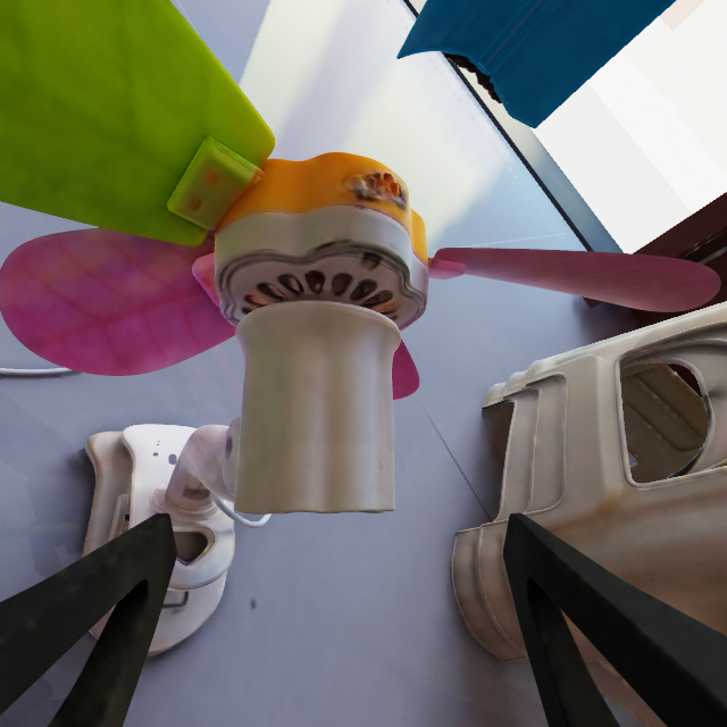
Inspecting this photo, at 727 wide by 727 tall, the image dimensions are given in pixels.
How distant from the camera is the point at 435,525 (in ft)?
1.412

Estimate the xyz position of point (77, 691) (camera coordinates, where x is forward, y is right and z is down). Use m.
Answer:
(0.083, -0.054, 0.062)

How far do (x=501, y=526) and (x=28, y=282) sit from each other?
38.8 cm

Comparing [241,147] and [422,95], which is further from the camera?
[422,95]

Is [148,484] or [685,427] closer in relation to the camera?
[148,484]

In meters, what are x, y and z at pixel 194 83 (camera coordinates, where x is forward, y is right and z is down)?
(0.110, -0.043, -0.071)

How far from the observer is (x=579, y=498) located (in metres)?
0.353

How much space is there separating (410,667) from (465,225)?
2.245ft

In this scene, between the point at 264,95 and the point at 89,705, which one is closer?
the point at 89,705

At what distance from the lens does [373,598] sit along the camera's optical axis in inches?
14.12

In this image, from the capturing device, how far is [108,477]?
28.7 cm

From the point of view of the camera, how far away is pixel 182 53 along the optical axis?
0.106 meters

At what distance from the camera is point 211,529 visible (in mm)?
245

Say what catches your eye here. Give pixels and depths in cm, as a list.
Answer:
- colorful toy fan [117, 77]: 10.2 cm

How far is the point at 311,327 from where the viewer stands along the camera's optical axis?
4.85 inches

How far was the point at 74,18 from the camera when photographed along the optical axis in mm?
93

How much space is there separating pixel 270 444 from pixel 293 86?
0.738m

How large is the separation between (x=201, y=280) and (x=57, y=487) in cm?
20.1
